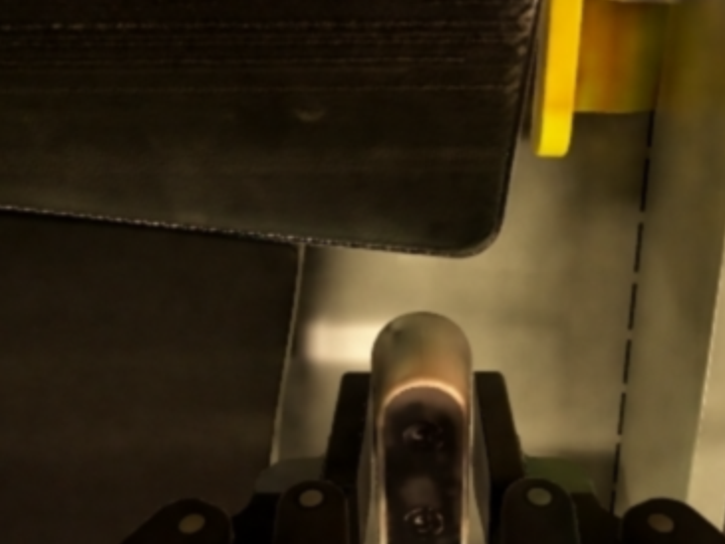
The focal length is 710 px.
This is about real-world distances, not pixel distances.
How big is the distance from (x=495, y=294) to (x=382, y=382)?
73 millimetres

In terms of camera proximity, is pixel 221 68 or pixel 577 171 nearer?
pixel 221 68

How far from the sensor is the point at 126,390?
0.197 metres

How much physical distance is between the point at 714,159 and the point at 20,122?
6.29 inches

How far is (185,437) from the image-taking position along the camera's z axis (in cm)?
20.2

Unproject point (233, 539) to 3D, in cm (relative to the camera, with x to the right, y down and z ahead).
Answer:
(-2.1, 4.4, 12.3)

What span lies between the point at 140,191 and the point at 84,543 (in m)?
0.105

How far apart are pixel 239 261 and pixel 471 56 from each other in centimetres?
7.8

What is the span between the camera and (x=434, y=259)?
20.6cm

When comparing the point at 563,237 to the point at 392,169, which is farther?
the point at 563,237

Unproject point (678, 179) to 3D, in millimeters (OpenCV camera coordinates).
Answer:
(77, -23, 166)

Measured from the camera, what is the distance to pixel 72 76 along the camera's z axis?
167 mm

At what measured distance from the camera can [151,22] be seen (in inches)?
6.31

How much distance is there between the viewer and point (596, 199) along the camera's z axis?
19.4cm

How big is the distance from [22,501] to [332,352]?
0.306 feet

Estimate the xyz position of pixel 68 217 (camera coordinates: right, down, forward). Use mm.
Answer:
(-73, -14, 182)

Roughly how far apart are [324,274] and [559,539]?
11.5 centimetres

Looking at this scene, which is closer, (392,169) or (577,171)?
(392,169)

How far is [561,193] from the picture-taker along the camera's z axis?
7.66 inches

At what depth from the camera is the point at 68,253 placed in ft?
0.604

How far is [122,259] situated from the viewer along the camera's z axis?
184mm
